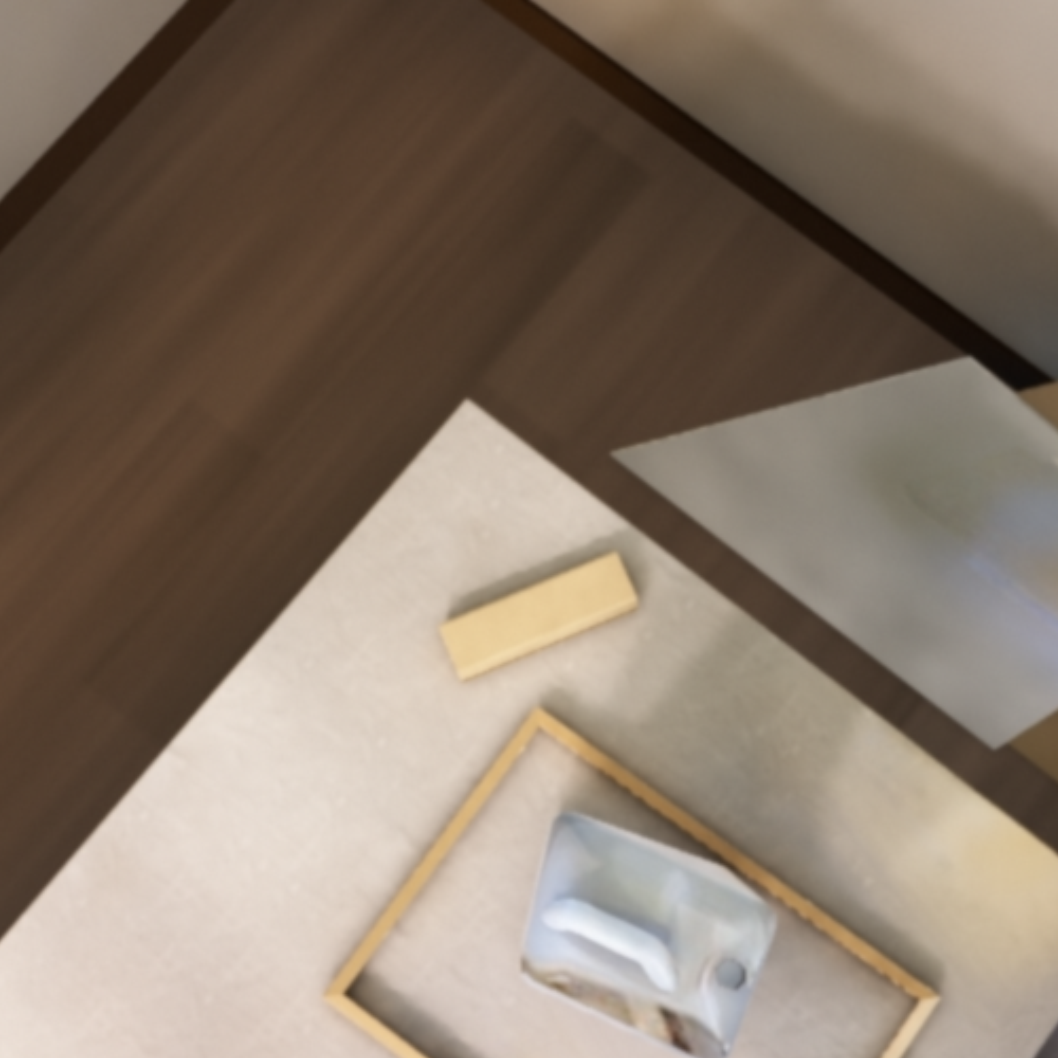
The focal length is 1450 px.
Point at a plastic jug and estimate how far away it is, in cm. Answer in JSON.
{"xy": [680, 942], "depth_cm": 107.0}
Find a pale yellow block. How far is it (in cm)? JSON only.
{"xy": [511, 621], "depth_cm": 130.5}
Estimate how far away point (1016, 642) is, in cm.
195.9
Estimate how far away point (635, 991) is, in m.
1.06
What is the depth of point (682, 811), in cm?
127.7
